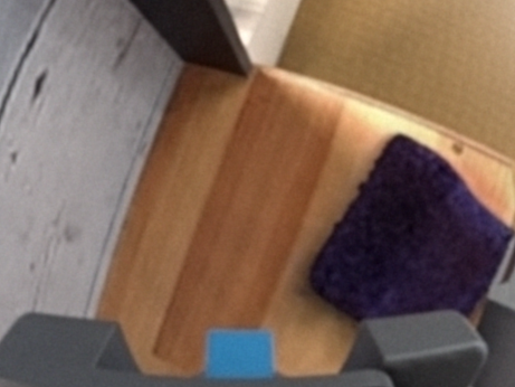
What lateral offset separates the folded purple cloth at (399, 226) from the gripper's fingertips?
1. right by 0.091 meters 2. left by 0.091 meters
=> 1. right by 0.091 meters
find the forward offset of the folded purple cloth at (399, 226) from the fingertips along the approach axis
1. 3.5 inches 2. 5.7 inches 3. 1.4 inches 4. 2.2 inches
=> 4. 2.2 inches
